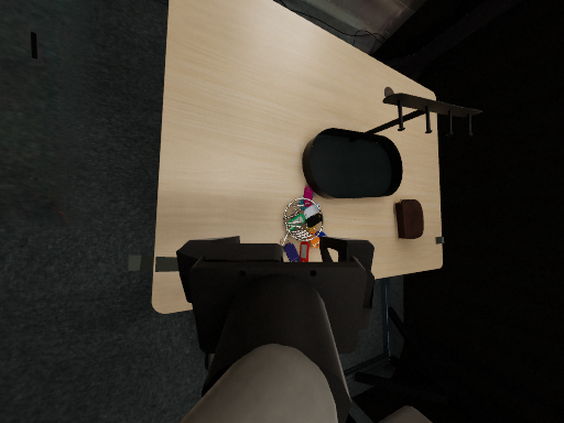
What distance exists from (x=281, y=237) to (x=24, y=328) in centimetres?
104.9

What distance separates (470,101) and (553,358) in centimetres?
153.3

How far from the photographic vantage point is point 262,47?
1.222 ft

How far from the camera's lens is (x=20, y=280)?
679 mm

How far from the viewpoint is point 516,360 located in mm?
1065

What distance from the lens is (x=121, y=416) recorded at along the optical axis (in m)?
0.780

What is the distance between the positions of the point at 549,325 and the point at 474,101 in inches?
53.68

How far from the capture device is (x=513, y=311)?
1075mm

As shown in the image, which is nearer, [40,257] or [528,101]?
[40,257]

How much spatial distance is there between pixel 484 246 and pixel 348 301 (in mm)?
1663

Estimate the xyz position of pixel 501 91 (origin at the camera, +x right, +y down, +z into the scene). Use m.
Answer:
(1.353, -0.736, 1.153)

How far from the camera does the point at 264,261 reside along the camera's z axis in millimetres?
110

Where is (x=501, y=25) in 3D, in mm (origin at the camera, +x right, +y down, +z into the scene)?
(1325, -1119, 1129)

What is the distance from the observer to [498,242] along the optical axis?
1.143m

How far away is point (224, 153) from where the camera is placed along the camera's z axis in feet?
1.080

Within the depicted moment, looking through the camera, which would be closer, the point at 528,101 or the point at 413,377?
the point at 528,101

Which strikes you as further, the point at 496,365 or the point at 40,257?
the point at 496,365
